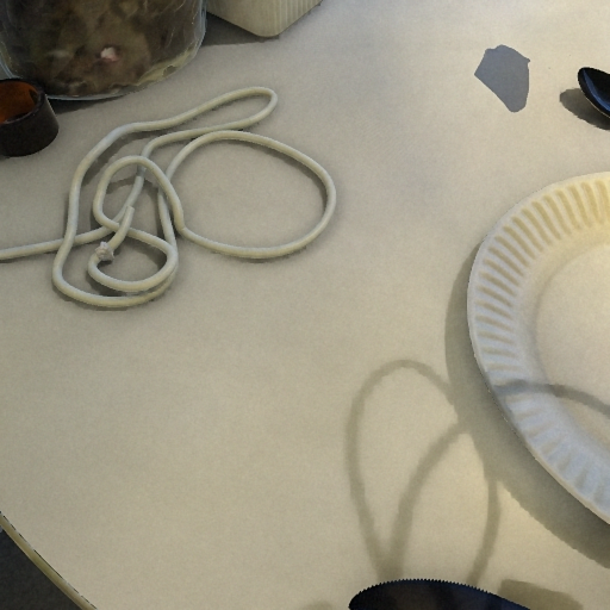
**Question:** Please report the distance between the lens and the white cable seen at column 168, row 277. I need it in inches.
**Answer:** 12.1

**Question:** Can you measure the white cable seen at column 168, row 277 to the spot at pixel column 352, row 315, in inches?
**Answer:** 4.0

**Question:** The spot at pixel column 436, row 477 is it farther from camera than the spot at pixel column 226, row 263?
**Answer:** no

